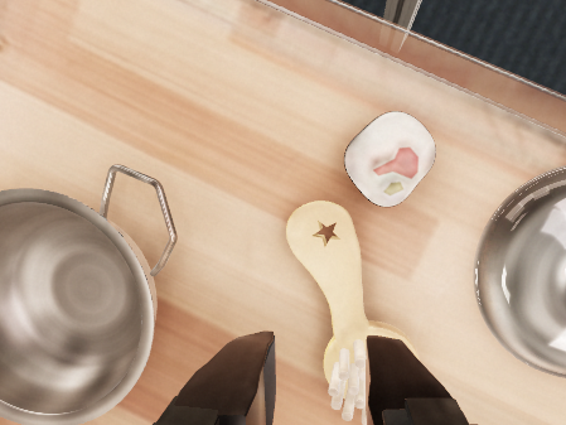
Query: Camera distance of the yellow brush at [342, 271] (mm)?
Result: 152 mm
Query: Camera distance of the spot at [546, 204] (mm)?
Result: 131 mm
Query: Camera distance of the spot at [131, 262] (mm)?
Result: 147 mm
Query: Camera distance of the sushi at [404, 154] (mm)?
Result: 129 mm
